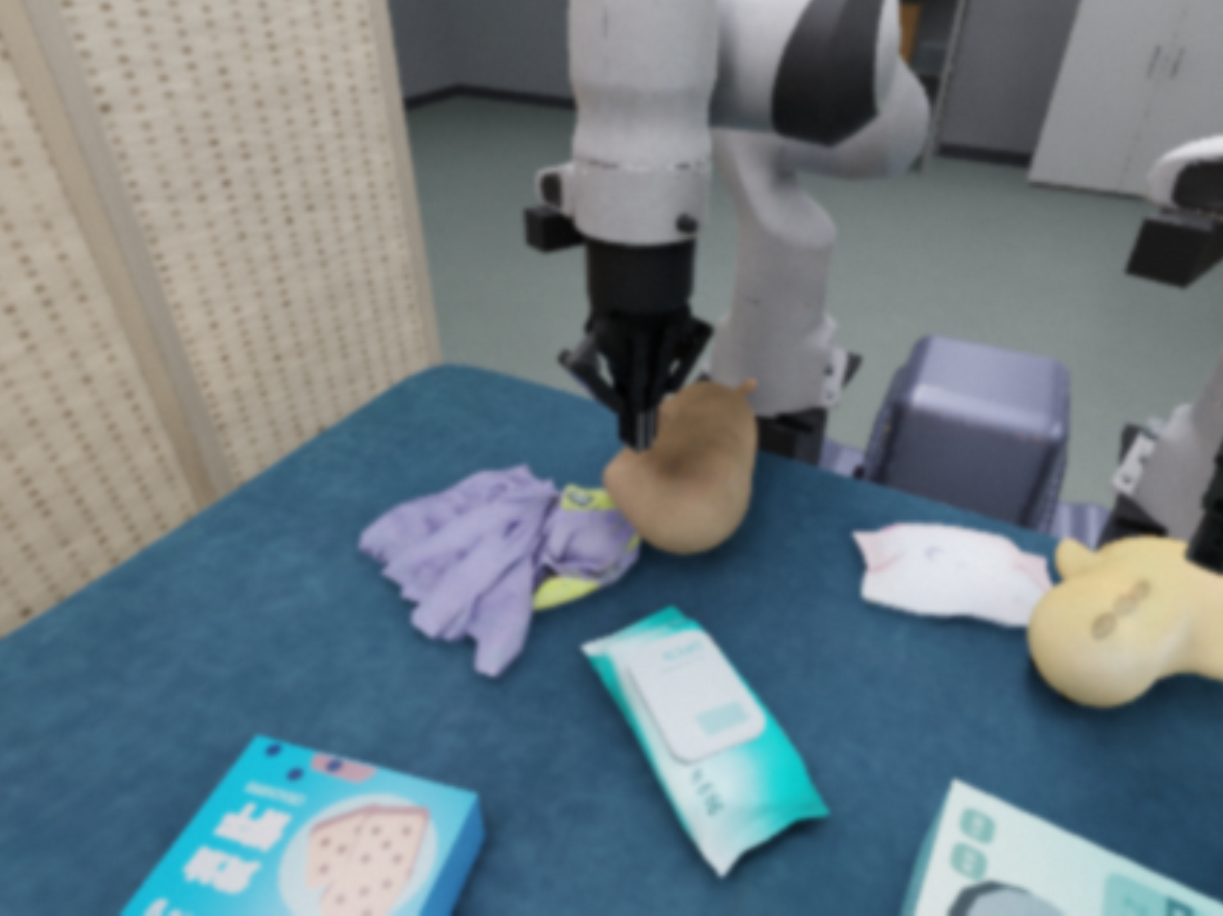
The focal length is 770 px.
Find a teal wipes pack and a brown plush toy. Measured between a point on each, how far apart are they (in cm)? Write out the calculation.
Teal wipes pack: at (738, 772), depth ~ 51.8 cm
Brown plush toy: at (698, 458), depth ~ 68.5 cm
Gap across the image ~ 21.2 cm
Depth gap = 68.5 - 51.8 = 16.7 cm
Distance = sqrt(gap across the image**2 + depth gap**2) = sqrt(21.2**2 + 16.7**2) = 27.0 cm
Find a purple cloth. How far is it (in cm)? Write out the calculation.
Location: (446, 538)
Edge pixels: (413, 616), (575, 487)
Size in pixels = sqrt((575 - 413)**2 + (616 - 487)**2) = 207 px
True size ~ 19.2 cm
Depth = focal length * true size / size in pixels = 770 * 19.2 / 207 = 71.4 cm
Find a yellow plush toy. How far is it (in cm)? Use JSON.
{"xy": [1105, 625], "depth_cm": 56.9}
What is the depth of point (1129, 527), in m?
0.798
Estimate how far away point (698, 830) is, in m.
0.506
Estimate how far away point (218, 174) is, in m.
1.095
